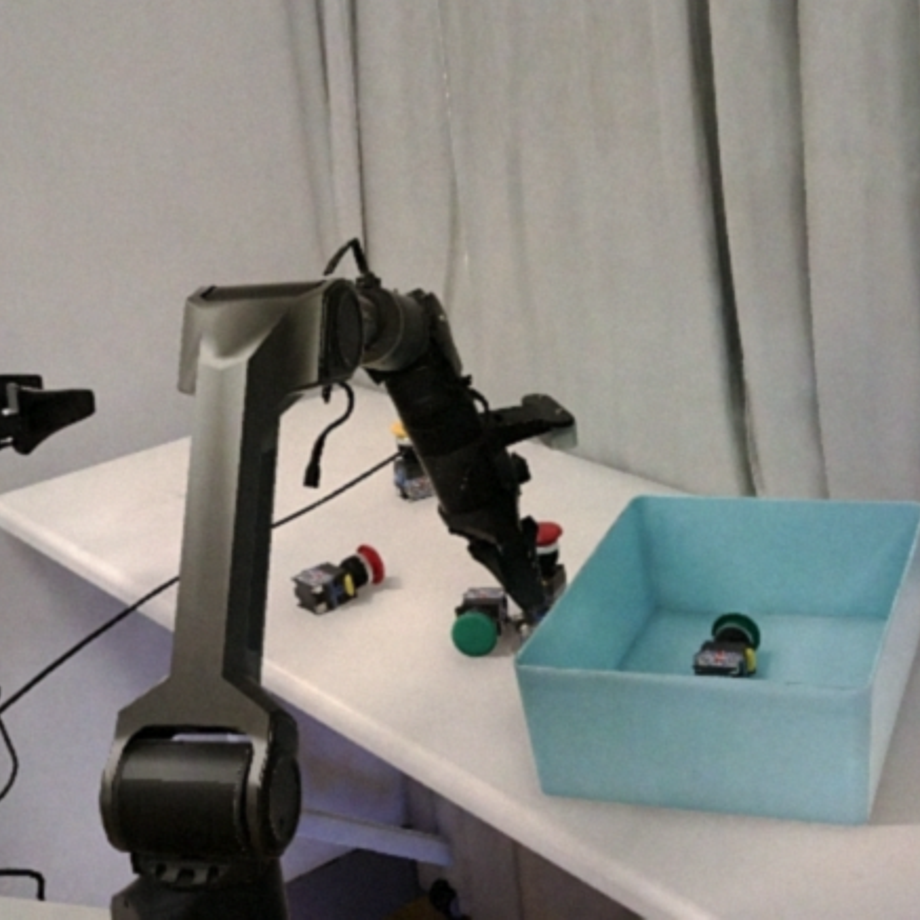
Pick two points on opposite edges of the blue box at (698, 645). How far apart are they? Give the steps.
Physical span ≈ 27.1 cm
Opposite edges: (534, 629), (911, 666)
Span in pixels = sqrt((911 - 534)^2 + (666 - 629)^2) = 379 px
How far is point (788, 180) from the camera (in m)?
1.507
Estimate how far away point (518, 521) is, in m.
1.320
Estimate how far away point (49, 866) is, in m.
2.074
